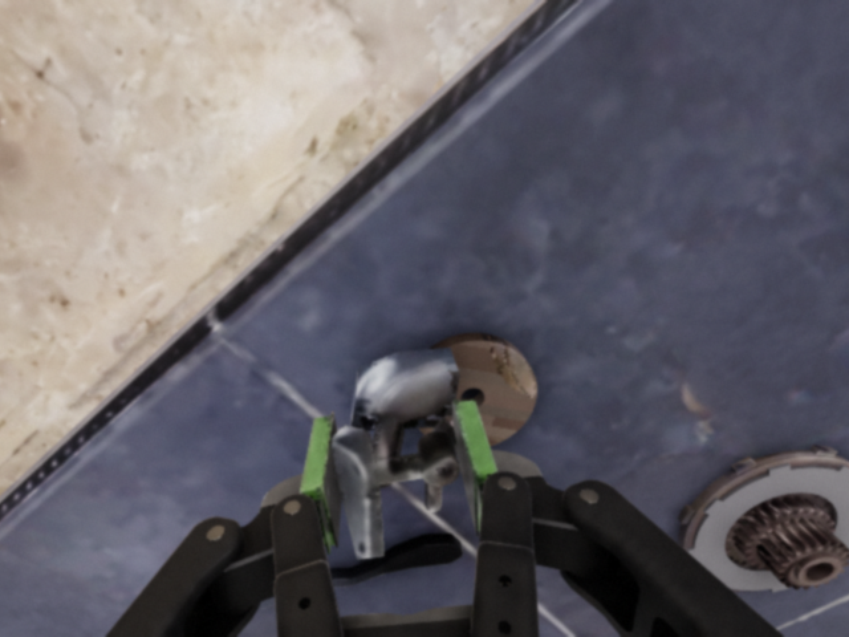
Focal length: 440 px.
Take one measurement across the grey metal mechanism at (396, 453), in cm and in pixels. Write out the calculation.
Real span ≈ 4.0 cm
Opposite edges: (332, 453), (456, 453)
Span in pixels = 456 − 332 = 124 px
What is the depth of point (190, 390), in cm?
22.8
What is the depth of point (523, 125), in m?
0.181
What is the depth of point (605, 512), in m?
0.103
